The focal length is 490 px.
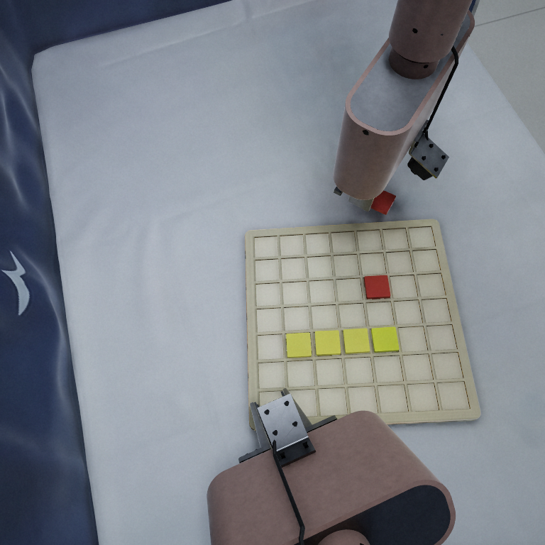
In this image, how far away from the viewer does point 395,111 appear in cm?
35.6

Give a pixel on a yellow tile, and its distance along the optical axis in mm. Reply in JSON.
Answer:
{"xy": [353, 336], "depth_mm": 506}

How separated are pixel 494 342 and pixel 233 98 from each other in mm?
447

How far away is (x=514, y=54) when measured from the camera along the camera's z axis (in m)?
1.668

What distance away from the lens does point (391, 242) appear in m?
0.556

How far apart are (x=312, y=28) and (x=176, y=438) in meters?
0.590

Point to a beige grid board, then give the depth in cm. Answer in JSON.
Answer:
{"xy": [290, 300], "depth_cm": 53.2}

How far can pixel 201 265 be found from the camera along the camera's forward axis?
1.839 ft

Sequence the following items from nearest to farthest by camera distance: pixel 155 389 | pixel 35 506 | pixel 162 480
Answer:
pixel 35 506, pixel 162 480, pixel 155 389

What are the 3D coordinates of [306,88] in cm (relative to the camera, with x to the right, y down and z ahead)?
(4.6, -25.1, 66.6)

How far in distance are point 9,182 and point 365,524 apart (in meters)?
0.445

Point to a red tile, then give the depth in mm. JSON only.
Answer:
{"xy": [375, 289], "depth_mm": 527}

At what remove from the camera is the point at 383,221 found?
1.881 feet

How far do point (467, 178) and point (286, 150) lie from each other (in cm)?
22.4

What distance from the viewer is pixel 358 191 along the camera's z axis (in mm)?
424

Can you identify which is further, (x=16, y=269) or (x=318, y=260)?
(x=318, y=260)

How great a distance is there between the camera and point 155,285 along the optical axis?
21.77 inches

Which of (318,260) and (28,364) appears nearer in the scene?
(28,364)

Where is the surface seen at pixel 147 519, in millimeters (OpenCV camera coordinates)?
(-116, 229, 454)

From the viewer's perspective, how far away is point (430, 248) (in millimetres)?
548
